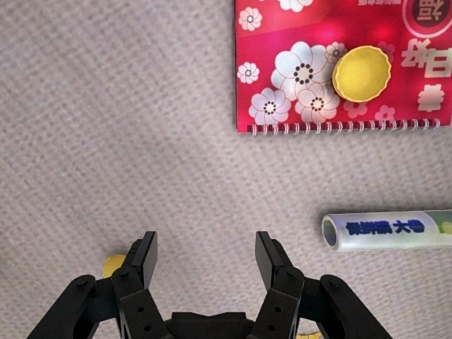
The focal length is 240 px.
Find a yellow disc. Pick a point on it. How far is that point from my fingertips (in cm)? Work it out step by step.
Where the fingertips would meet: at (206, 242), depth ≈ 16.6 cm
Yellow disc: at (370, 79), depth ≈ 22.0 cm
Forward = object depth - fingertip depth = 22.0 - 16.6 = 5.4 cm
Right of the fingertips ≈ 15.4 cm
Down from the fingertips ≈ -13.2 cm
Straight-line distance = √(forward² + right² + down²) = √(5.4² + 15.4² + (-13.2)²) = 21.0 cm
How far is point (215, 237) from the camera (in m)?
0.276
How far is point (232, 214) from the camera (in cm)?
26.9
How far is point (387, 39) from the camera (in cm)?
21.6
